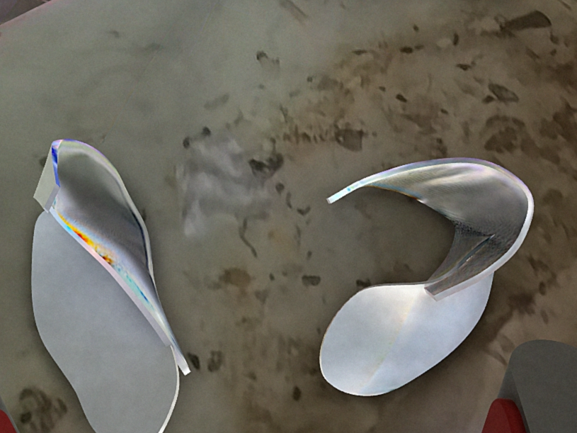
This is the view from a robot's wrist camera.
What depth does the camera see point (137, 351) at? About 0.219 metres.
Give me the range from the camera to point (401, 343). About 0.223 metres.
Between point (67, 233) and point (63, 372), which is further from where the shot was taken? Point (67, 233).
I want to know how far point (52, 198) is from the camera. About 0.194 metres.
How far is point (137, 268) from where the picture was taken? About 0.235 metres.
